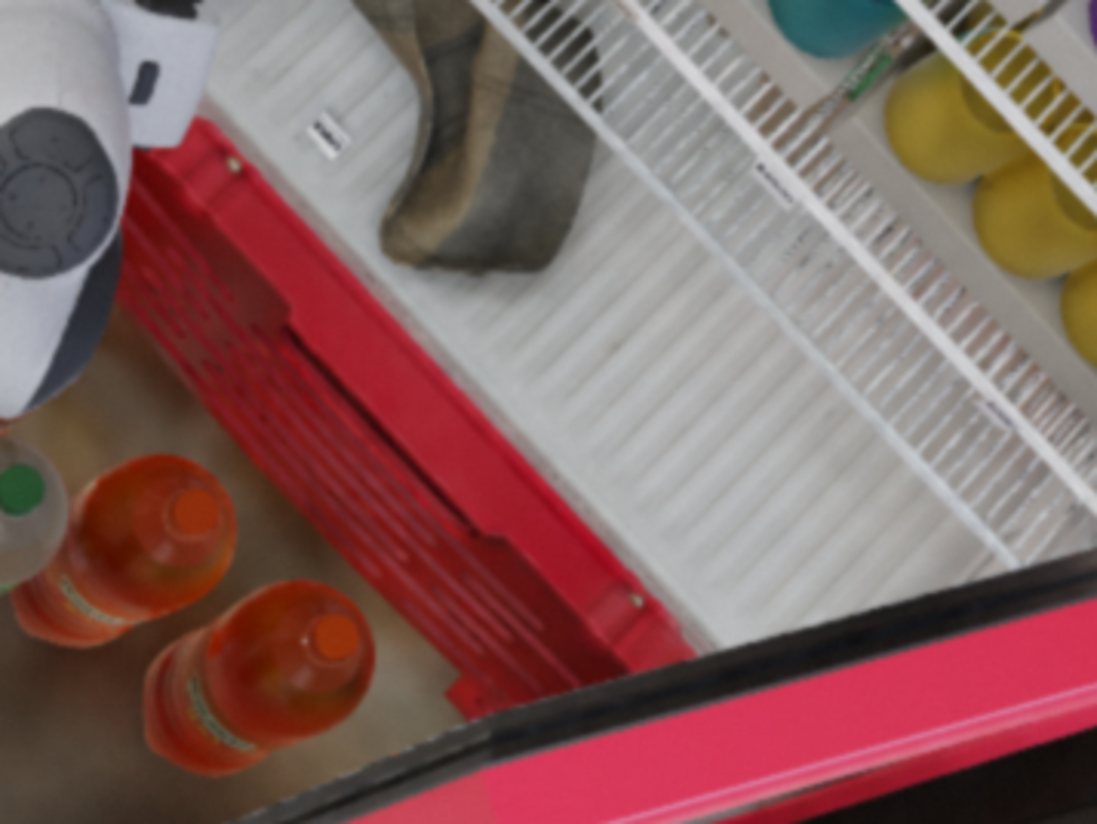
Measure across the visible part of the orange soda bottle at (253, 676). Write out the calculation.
Actual size ≈ 9.2 cm
Endpoints: (223, 615), (288, 746)
Size in pixels = √((288 - 223)² + (746 - 615)²) = 146 px
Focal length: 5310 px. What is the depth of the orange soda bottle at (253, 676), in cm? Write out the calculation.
Depth = focal length × actual size / size in pixels = 5310 × 9.2 / 146 = 334.6 cm
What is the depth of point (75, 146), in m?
2.178
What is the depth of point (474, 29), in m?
3.185
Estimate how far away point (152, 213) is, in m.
3.255
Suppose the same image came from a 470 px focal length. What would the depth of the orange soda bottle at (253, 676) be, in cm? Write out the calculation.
Depth = focal length × actual size / size in pixels = 470 × 9.2 / 146 = 29.6 cm
